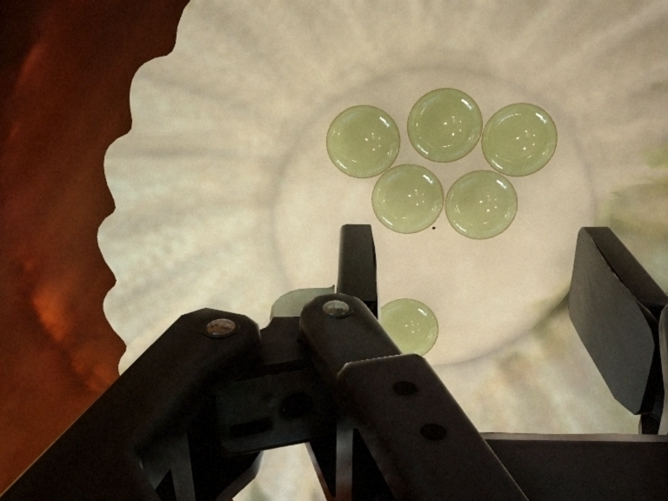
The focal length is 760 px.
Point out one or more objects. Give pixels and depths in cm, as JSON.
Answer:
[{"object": "green glass disc", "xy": [516, 149], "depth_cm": 19.1}]

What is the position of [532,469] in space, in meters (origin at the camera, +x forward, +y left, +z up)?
(0.093, -0.024, -0.027)

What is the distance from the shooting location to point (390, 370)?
0.099 m

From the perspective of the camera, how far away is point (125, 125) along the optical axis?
203 millimetres

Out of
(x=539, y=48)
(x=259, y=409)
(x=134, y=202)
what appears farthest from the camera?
(x=539, y=48)

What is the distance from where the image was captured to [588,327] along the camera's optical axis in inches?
6.16

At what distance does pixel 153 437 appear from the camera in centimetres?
9.5

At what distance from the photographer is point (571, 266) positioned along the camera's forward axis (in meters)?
0.215

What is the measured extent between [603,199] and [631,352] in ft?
0.259

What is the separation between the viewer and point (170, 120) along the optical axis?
163 millimetres

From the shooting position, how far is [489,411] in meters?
0.217

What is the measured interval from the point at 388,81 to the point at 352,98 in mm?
10

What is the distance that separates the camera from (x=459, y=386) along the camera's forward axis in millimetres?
225

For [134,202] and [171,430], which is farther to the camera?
[134,202]

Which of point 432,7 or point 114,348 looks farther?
point 114,348

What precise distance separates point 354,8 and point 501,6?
33mm

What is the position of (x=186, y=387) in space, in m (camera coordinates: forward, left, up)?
(0.104, 0.020, -0.019)
